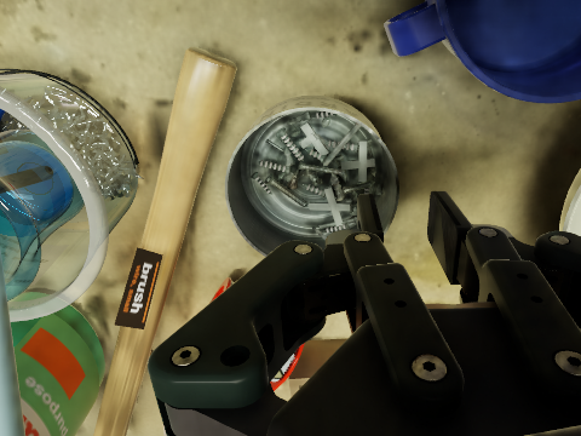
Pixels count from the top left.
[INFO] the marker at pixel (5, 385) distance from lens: 161 millimeters
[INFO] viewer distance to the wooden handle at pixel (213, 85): 195 millimeters
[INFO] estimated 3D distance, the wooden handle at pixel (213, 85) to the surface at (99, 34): 62 millimeters
